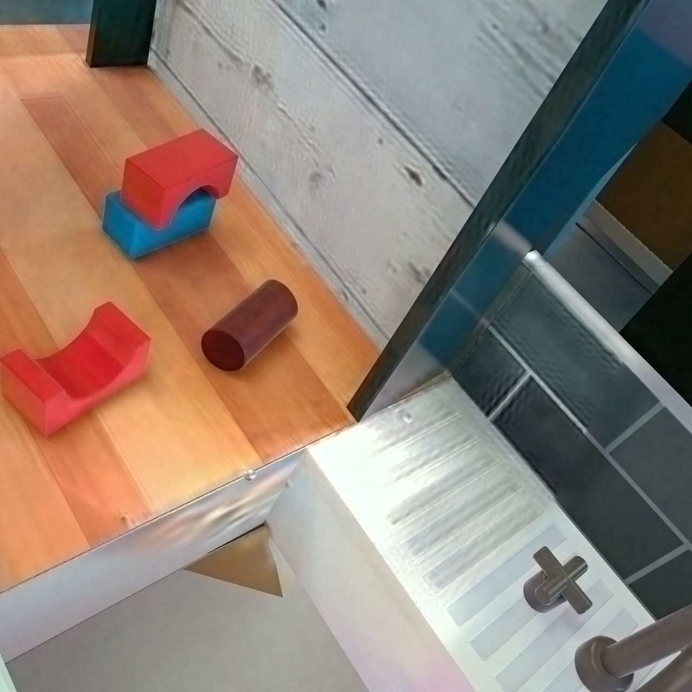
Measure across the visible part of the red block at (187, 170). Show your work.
Physical span: about 6.8 cm
Edge pixels: (123, 204), (229, 149)
Span in the image = sqrt((229 - 123)^2 + (204 - 149)^2) = 119 px
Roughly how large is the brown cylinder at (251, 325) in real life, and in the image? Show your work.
Physical span: about 6.1 cm
Edge pixels: (209, 361), (291, 292)
Span in the image = sqrt((291 - 209)^2 + (361 - 292)^2) = 107 px
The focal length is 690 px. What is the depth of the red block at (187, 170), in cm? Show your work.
Distance from the camera = focal length * physical span / span in the image = 690 * 6.8 / 119 = 39.4 cm
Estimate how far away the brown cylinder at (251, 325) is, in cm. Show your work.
Distance from the camera = focal length * physical span / span in the image = 690 * 6.1 / 107 = 39.3 cm
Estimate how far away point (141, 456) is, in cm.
32.5
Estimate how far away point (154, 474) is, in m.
0.32
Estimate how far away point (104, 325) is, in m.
0.33
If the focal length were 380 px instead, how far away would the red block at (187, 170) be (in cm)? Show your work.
Distance from the camera = focal length * physical span / span in the image = 380 * 6.8 / 119 = 21.7 cm
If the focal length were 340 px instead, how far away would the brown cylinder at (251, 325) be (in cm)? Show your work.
Distance from the camera = focal length * physical span / span in the image = 340 * 6.1 / 107 = 19.4 cm
